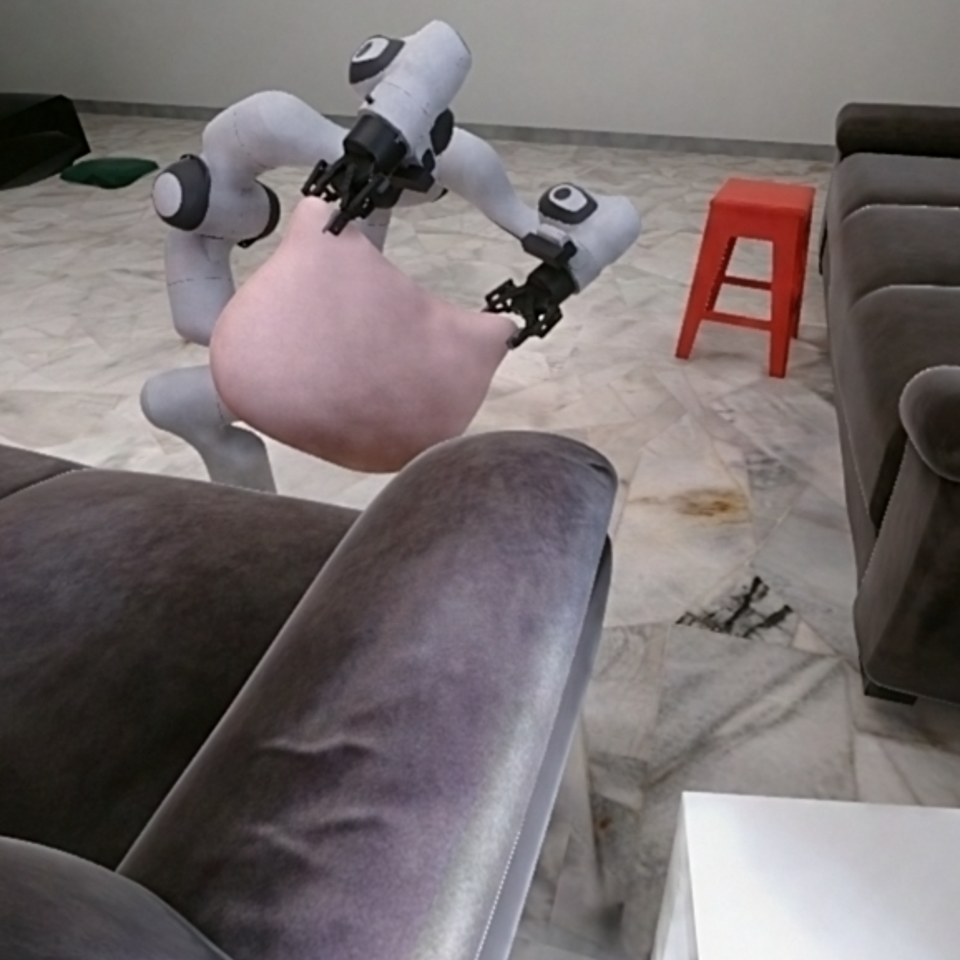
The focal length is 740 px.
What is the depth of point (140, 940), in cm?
33.3
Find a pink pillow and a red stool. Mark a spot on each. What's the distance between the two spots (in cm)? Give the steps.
Pink pillow: pixel (364, 387), depth: about 100.9 cm
Red stool: pixel (771, 215), depth: about 189.9 cm
Gap in the image plane: about 97.0 cm
Depth gap = 189.9 - 100.9 = 89.0 cm
Distance = sqrt(gap in the image plane^2 + depth gap^2) = sqrt(97.0^2 + 89.0^2) = 131.6 cm
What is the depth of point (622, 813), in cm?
104.6
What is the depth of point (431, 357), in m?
1.088
